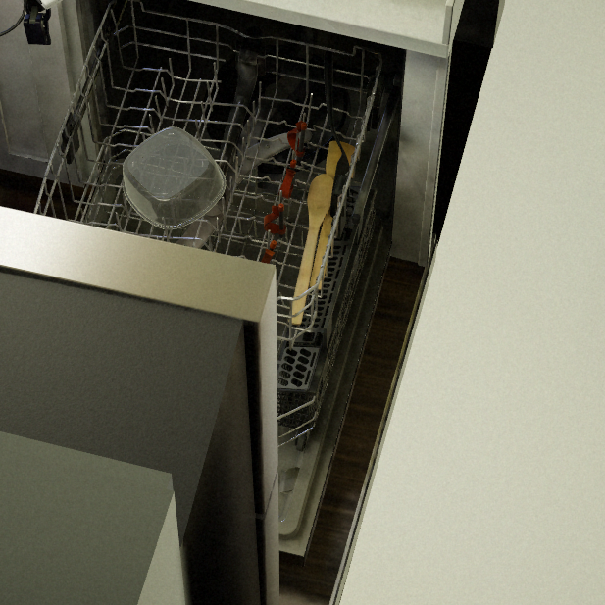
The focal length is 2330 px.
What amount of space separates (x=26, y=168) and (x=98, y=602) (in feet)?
8.726

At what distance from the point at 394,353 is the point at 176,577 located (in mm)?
2379

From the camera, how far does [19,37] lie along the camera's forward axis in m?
4.286

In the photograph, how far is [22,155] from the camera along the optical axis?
4.649 meters

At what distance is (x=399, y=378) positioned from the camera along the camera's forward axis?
4.545 meters

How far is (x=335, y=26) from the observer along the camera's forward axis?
3.944 metres

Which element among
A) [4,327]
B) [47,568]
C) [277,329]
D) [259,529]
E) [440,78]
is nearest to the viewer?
[47,568]

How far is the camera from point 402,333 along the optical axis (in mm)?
4676

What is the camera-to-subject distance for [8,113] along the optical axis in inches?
178.39

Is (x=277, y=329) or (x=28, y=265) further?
(x=277, y=329)

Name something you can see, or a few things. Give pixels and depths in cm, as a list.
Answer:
- wooden utensil (320, 196): 419.1 cm
- dishwasher rack (301, 441): 431.2 cm
- clear container (174, 155): 412.9 cm

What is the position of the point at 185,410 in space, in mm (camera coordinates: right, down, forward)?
(-135, 125, 2703)

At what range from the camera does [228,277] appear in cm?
278.6

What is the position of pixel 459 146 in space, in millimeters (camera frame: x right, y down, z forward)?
(329, -327, 4891)

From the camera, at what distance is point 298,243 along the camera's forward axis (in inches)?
181.12

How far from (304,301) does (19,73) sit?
2.461 feet

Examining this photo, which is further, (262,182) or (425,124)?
(262,182)

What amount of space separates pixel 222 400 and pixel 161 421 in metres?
0.076
